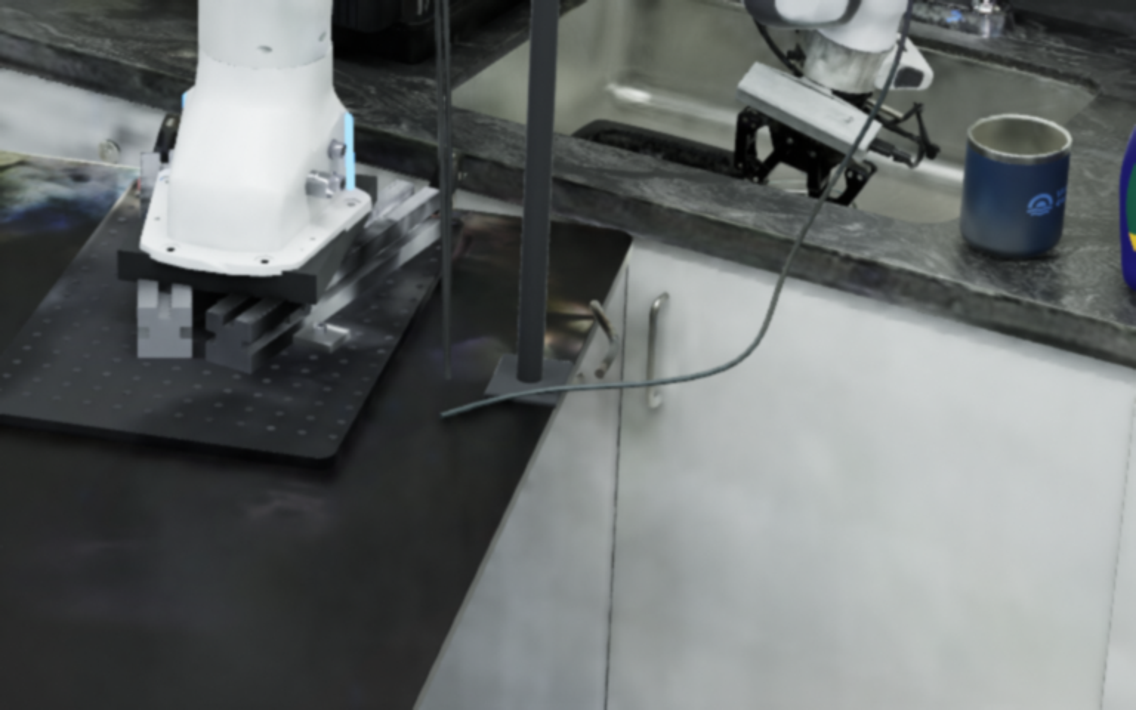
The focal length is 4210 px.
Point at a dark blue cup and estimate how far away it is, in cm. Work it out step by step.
Position in the image: (1022, 201)
Edge pixels: (1007, 257), (1021, 115)
Apparent span = √((1021 − 1007)² + (257 − 115)²) = 143 px
True span ≈ 13.0 cm
Depth = focal length × true span / apparent span = 4210 × 13.0 / 143 = 382.7 cm
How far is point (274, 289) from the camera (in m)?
3.44
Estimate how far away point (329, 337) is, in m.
3.46
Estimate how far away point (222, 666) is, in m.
3.04
